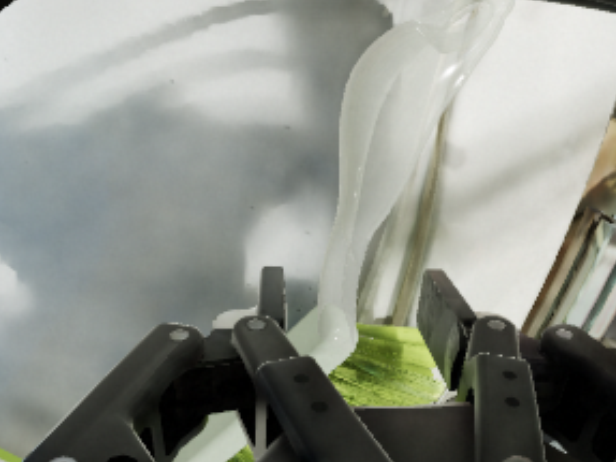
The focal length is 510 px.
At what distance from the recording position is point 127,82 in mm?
174

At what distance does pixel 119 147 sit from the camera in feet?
0.606

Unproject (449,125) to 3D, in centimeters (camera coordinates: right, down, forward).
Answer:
(5.5, -4.0, 19.1)

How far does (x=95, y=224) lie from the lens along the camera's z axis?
19.9cm

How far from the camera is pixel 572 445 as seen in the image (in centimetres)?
11.3

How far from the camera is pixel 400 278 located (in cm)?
23.6

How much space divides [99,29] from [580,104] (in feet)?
0.716

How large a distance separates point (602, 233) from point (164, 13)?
0.935 ft

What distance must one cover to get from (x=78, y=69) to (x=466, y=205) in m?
0.166

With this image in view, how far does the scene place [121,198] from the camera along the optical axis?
0.194 m

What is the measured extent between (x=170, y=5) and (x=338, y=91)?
0.217ft

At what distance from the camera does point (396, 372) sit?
0.199 metres

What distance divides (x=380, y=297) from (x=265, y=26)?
0.130 m

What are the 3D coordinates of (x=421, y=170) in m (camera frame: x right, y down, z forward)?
(0.047, -0.024, 0.206)

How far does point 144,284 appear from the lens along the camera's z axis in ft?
0.688

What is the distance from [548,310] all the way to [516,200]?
150 millimetres

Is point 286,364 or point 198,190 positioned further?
point 198,190

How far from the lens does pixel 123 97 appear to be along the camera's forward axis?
17.7cm

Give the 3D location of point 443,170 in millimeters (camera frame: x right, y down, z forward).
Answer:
(54, -24, 200)
